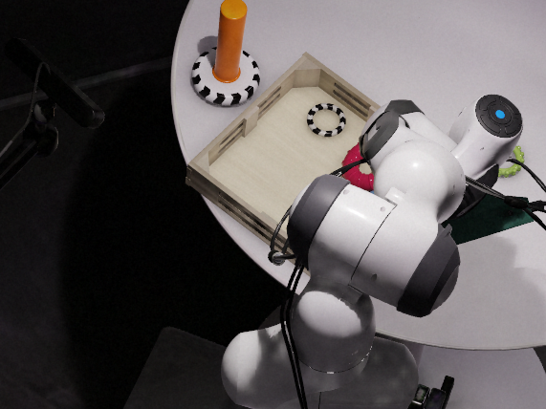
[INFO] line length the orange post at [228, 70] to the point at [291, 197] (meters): 0.22
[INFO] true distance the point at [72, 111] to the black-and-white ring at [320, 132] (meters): 0.63
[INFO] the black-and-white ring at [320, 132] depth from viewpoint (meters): 4.54
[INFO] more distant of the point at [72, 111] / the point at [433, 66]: point at [433, 66]
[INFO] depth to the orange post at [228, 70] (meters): 4.53
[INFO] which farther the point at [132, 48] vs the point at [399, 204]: point at [132, 48]
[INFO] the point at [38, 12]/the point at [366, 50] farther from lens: point at [38, 12]
